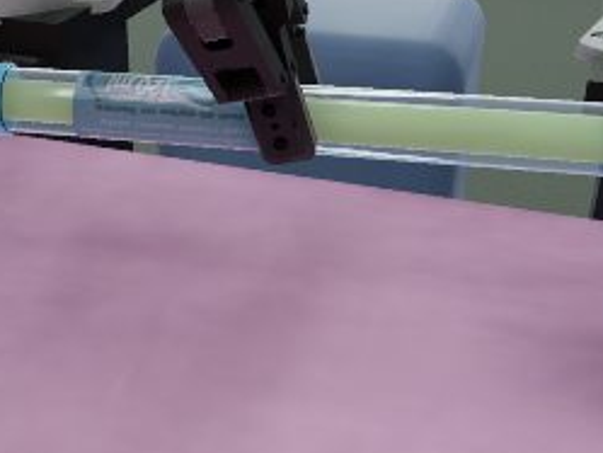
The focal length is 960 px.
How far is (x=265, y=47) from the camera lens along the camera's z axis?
326 mm

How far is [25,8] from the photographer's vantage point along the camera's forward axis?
2.118ft

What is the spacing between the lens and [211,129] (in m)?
0.39

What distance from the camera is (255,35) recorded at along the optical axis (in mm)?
316

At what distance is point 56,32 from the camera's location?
2.071ft

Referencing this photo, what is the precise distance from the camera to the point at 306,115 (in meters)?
0.38
